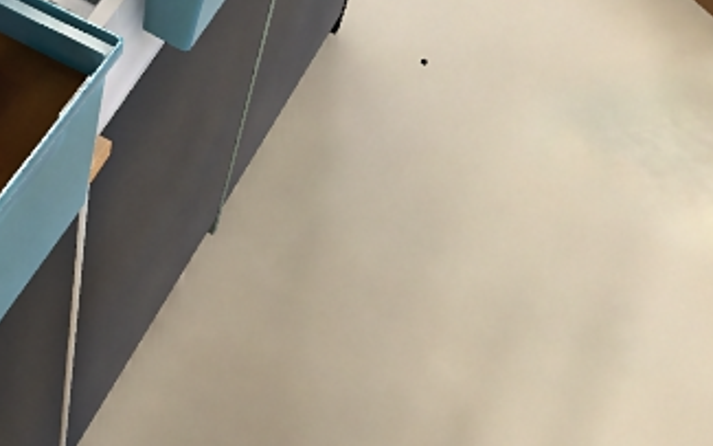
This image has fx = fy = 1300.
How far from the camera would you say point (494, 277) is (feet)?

5

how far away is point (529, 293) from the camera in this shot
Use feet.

5

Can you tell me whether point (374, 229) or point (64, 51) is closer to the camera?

point (64, 51)

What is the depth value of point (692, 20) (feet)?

6

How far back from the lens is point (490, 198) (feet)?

5

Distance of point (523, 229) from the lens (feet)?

5

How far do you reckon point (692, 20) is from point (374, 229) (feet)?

2

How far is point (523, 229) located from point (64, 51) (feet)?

3

